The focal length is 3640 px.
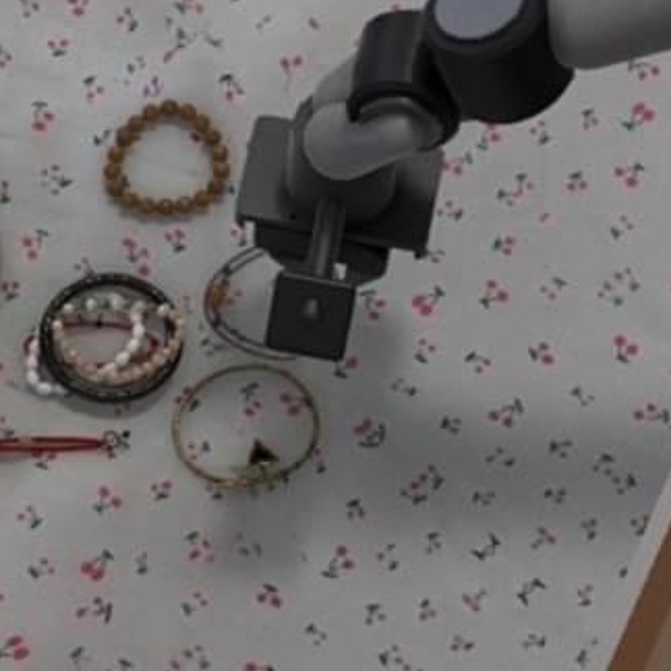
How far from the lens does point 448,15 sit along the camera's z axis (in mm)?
1768

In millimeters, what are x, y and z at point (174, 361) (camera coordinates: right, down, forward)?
(-88, 14, 2000)

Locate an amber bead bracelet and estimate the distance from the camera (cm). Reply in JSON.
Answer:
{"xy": [117, 152], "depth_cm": 204.9}

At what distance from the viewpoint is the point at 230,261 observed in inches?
79.84

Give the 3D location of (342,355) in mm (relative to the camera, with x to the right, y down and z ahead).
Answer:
(4, 10, 1855)

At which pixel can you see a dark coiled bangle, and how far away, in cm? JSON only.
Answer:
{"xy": [46, 332], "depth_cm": 200.2}

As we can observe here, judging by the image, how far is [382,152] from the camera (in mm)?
1813

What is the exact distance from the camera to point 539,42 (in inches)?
69.30

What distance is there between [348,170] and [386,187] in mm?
49

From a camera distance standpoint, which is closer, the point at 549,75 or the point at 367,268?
the point at 549,75

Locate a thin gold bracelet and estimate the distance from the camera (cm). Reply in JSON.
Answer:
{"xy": [259, 458], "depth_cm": 196.9}

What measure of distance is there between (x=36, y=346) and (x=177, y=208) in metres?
0.114

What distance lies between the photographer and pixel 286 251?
191.9 cm

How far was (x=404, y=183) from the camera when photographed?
1915 millimetres

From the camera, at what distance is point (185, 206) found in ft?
6.680

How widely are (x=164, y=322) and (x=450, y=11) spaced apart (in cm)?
32.0

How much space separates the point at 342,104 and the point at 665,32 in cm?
18.5

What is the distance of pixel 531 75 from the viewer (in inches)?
69.63
